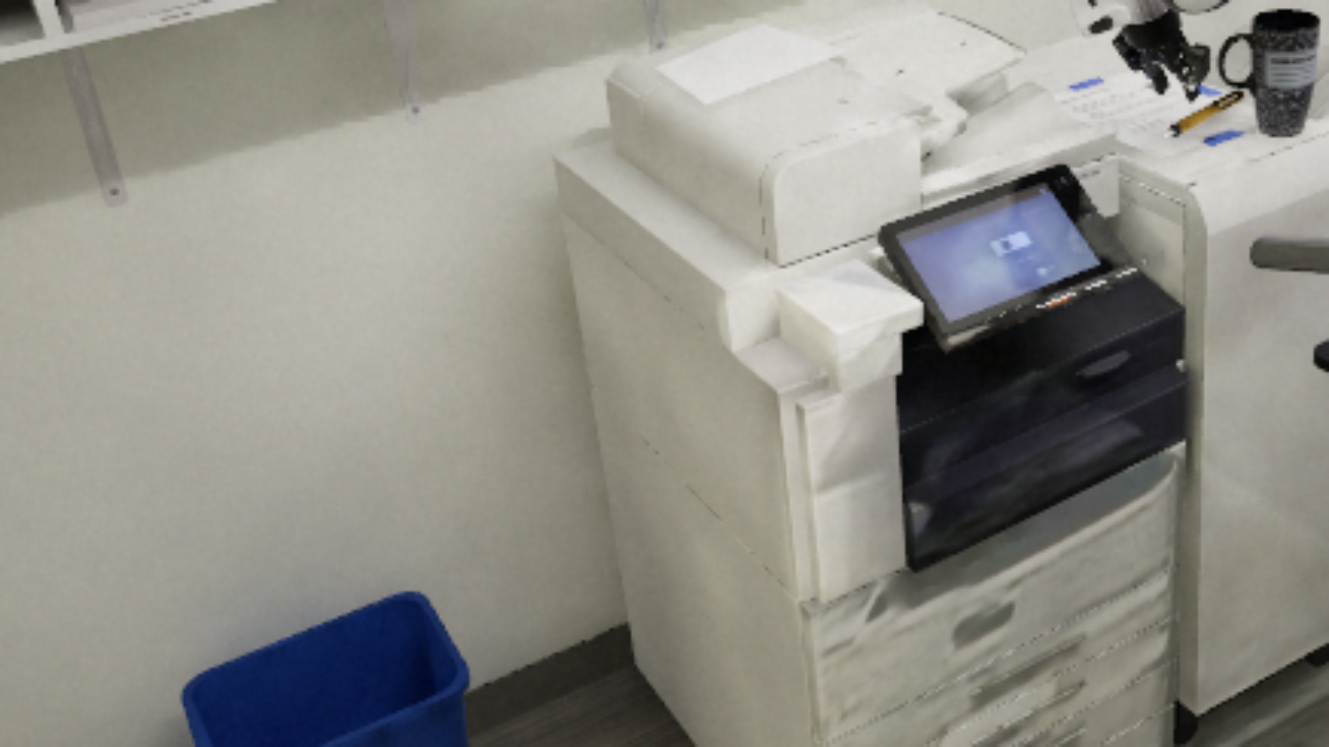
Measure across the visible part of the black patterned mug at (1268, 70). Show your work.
Physical size: about 17.2 cm
Edge pixels: (1268, 9), (1268, 137)
Size in the image = 137 - 9 = 128 px
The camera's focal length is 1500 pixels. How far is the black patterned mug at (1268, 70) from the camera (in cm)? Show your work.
Distance = focal length * physical size / size in the image = 1500 * 17.2 / 128 = 201.6 cm
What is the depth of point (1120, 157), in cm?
202.2
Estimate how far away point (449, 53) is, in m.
2.149
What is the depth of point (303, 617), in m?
2.322
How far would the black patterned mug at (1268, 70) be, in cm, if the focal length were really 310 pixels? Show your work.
Distance = focal length * physical size / size in the image = 310 * 17.2 / 128 = 41.7 cm
